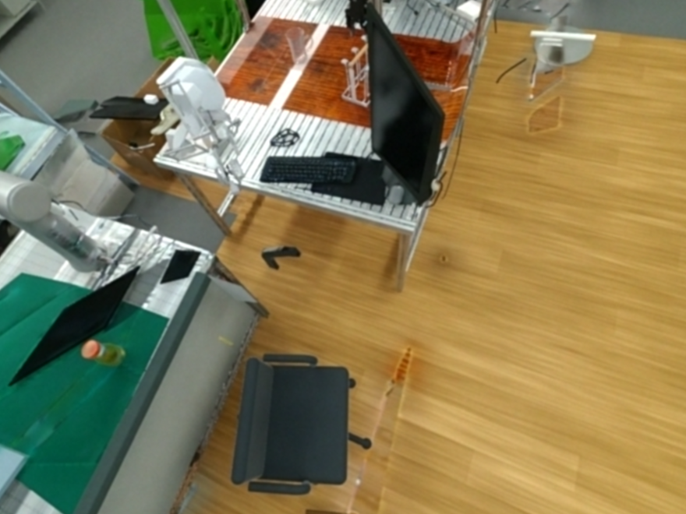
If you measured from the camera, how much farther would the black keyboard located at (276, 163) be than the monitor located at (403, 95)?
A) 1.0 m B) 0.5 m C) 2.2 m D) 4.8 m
B)

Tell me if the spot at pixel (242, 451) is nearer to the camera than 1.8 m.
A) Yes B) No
A)

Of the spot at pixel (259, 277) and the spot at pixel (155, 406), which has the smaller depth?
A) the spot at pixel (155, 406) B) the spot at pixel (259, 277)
A)

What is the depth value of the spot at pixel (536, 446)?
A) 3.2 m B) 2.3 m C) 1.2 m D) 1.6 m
D)

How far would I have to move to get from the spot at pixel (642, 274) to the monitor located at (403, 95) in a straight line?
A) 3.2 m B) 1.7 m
B)

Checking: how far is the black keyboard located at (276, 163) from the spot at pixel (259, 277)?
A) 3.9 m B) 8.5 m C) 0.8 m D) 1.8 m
C)

